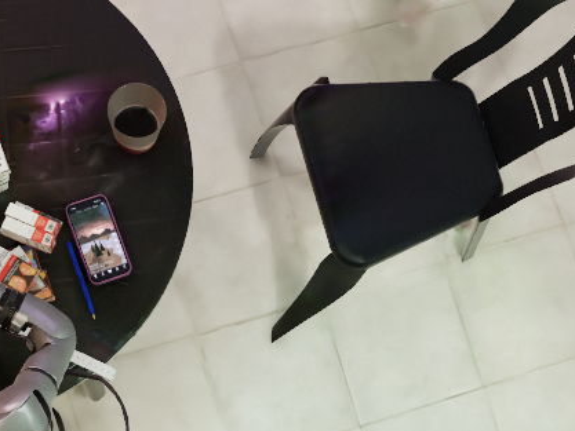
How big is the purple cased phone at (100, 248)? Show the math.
Actual span ≈ 16.0 cm
Edges: (83, 199), (112, 279)
Span in the image = √((112 - 83)² + (279 - 199)²) = 85 px
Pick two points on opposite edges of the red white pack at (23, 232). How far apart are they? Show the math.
Actual span ≈ 9.8 cm
Edges: (2, 224), (54, 245)
Span in the image = √((54 - 2)² + (245 - 224)²) = 56 px
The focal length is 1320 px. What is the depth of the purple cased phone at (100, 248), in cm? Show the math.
Distance from the camera = focal length × actual span / span in the image = 1320 × 16.0 / 85 = 248.5 cm
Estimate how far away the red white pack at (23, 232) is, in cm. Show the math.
Distance from the camera = focal length × actual span / span in the image = 1320 × 9.8 / 56 = 231.0 cm
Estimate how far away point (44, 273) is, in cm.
237.2
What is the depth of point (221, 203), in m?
3.248
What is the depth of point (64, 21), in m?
2.506
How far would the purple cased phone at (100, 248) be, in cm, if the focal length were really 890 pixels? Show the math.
Distance from the camera = focal length × actual span / span in the image = 890 × 16.0 / 85 = 167.5 cm
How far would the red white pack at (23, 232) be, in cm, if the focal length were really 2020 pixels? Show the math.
Distance from the camera = focal length × actual span / span in the image = 2020 × 9.8 / 56 = 353.5 cm
